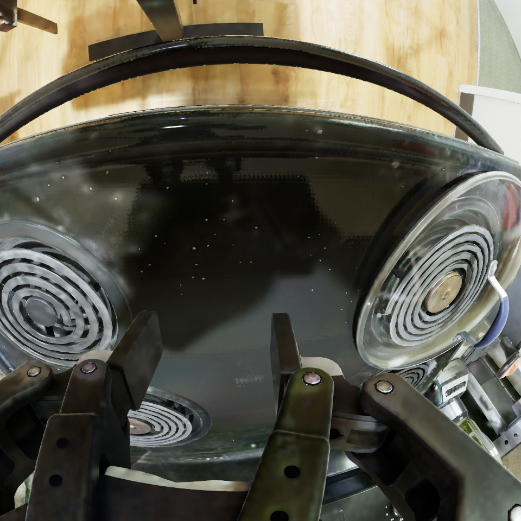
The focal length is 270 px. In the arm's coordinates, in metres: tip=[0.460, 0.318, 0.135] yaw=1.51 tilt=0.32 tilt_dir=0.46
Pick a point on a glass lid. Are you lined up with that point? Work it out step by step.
Glass lid: at (483, 216)
Where the gripper would land: (207, 227)
Offset right in the image ≈ 0.251 m
Offset up in the image ≈ 0.019 m
Image right, in the arm's axes = (cos(yaw), sin(yaw)) = (cos(1.51), sin(1.51)) = (0.061, 0.998)
Image up, in the arm's axes = (-sin(yaw), cos(yaw)) = (-0.998, 0.061)
Move = offset right · image right + offset up · image up = 0.251 · (0.061, 0.998) + 0.019 · (-0.998, 0.061) = (-0.004, 0.252) m
Goal = tip + move = (0.460, 0.318) + (-0.004, 0.252) = (0.456, 0.570) m
Distance to move = √((-0.004)² + 0.252²) = 0.252 m
Lined up (within 0.02 m)? 0.252 ≥ 0.02, so no
